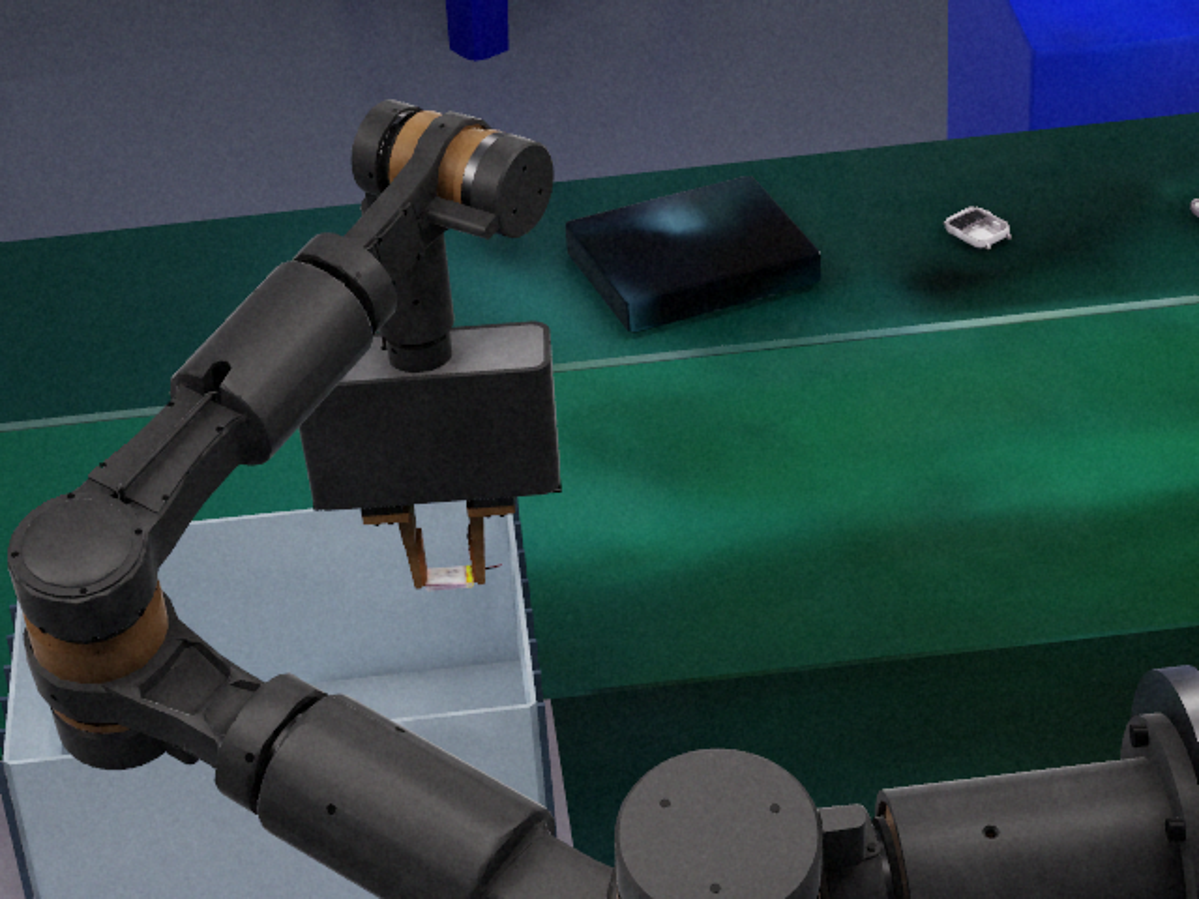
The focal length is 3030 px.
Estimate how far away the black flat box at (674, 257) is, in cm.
231.5
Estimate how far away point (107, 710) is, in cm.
144.2
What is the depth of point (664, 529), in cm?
206.5
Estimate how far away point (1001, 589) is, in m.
1.99
